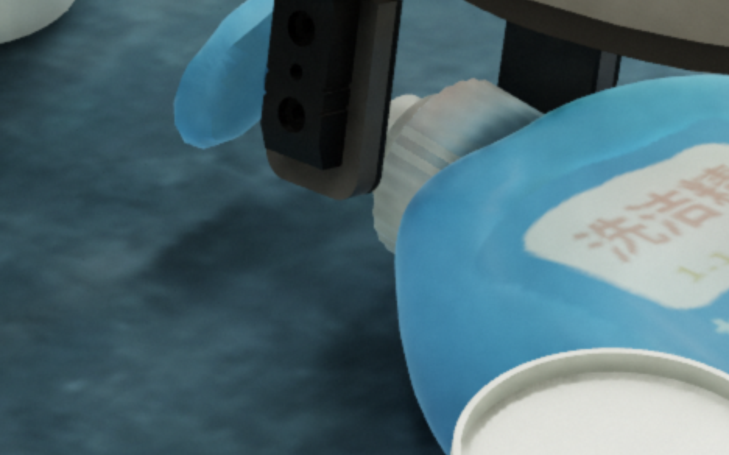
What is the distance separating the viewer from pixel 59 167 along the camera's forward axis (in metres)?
0.892

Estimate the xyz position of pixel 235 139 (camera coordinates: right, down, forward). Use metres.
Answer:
(-0.025, -0.017, 0.901)

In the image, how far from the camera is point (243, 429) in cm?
82.6

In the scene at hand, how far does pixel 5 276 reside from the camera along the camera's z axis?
2.827 feet

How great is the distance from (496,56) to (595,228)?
15.9 centimetres

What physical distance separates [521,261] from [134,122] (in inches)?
6.05

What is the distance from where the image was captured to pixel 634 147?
799mm

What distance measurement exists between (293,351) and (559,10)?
367mm

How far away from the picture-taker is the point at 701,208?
2.564 feet

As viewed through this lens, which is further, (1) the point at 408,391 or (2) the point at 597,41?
(1) the point at 408,391

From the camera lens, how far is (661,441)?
0.700 metres

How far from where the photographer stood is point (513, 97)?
83.8 centimetres

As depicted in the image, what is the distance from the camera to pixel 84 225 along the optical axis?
0.876 meters

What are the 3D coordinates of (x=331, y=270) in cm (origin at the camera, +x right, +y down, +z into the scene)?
(-0.6, 0.8, 86.7)

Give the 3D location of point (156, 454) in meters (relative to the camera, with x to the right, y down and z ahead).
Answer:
(-0.037, 0.041, 0.820)

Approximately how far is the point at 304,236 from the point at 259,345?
0.118 feet

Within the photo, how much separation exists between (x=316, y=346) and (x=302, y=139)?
2.19 inches

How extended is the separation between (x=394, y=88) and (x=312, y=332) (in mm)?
84

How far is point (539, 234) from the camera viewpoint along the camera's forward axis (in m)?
0.774
